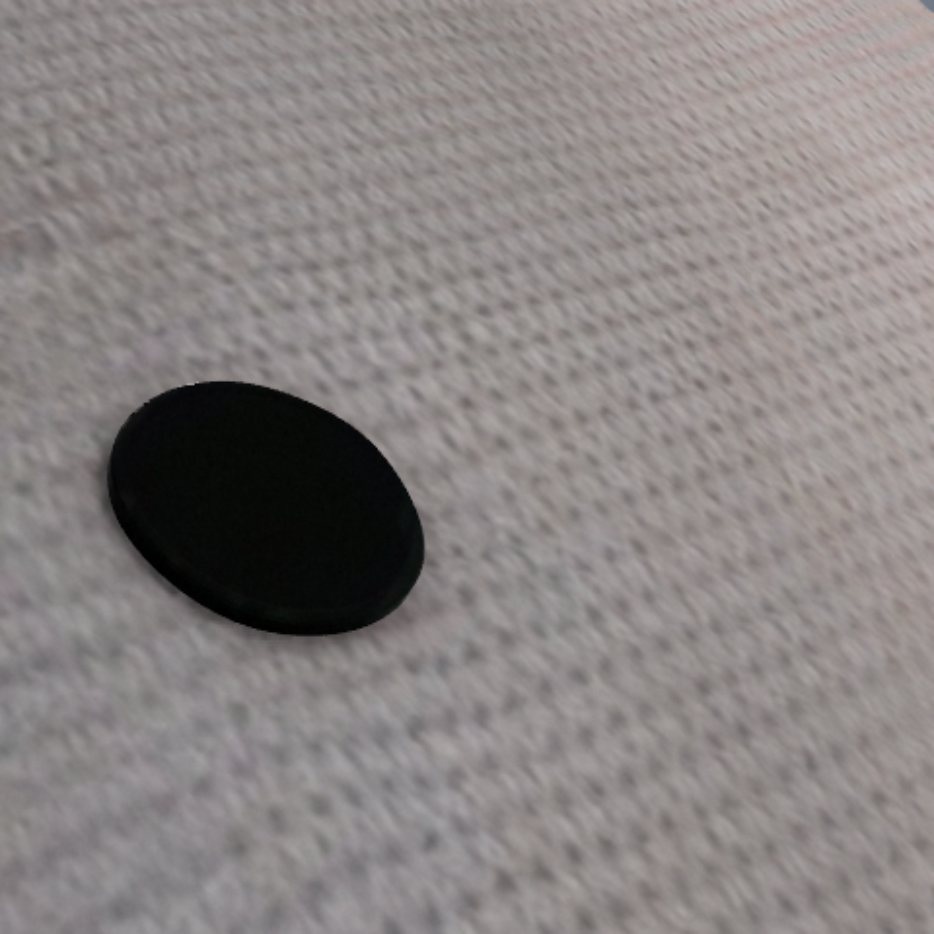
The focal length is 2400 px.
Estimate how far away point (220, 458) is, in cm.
43.9
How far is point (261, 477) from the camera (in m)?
0.439
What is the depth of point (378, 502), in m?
0.447
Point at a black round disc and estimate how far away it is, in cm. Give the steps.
Pixel: (294, 483)
Edge pixels: (116, 434), (415, 583)
Span in the image = √((415 − 116)² + (583 − 434)²) = 334 px
Actual span ≈ 6.0 cm
Depth = focal length × actual span / span in the image = 2400 × 6.0 / 334 = 43.1 cm
